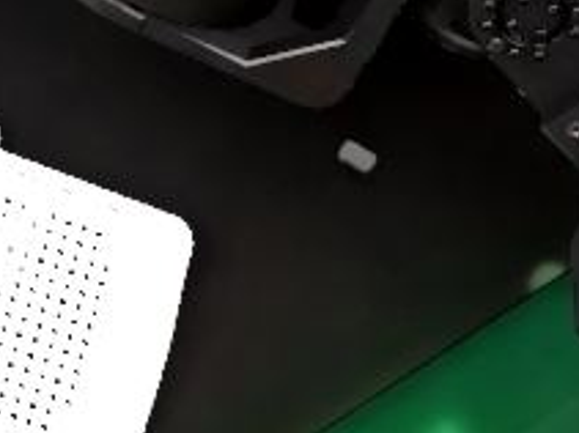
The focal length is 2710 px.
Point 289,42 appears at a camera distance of 76.9 centimetres.
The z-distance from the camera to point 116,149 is 95.7 centimetres.
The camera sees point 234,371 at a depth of 92.0 centimetres.
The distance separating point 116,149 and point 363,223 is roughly 9.1 centimetres.
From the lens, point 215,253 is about 94.1 centimetres away.
